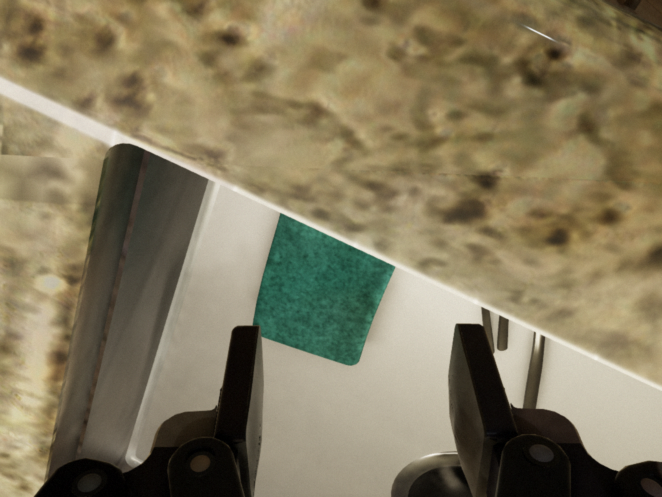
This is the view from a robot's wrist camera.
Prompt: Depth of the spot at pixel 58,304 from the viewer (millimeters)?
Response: 244 millimeters

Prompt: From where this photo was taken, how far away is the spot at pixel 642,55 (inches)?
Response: 6.1 inches

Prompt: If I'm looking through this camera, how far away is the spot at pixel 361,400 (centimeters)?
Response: 43.4 centimeters

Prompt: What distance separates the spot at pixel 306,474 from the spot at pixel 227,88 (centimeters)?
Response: 37.8 centimeters

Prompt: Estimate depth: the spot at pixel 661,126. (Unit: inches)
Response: 6.3 inches

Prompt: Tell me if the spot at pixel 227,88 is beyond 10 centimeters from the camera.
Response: Yep

